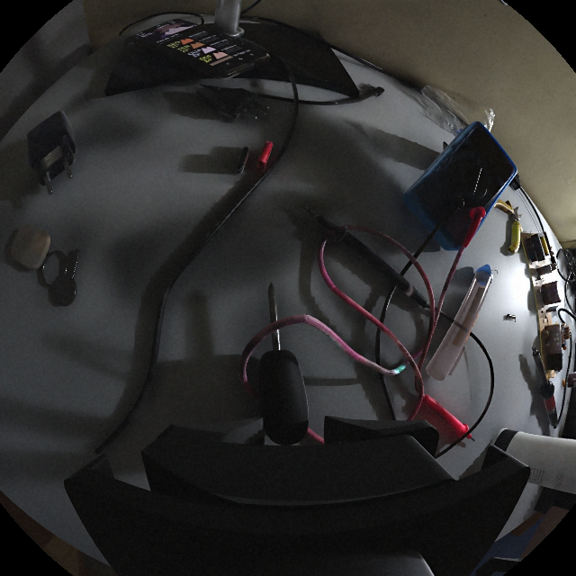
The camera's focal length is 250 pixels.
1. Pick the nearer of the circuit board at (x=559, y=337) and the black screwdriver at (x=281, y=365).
The black screwdriver, I think.
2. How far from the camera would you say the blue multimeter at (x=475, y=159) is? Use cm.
Maybe 15.2 centimeters.
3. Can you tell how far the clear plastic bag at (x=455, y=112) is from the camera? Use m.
Approximately 0.237 meters.
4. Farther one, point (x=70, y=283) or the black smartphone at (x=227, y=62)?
The black smartphone at (x=227, y=62) is further away.
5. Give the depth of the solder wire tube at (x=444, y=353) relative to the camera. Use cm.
Roughly 15.4 centimeters.
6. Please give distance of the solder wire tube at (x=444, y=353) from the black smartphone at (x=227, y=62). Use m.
Somewhere around 0.311 meters.
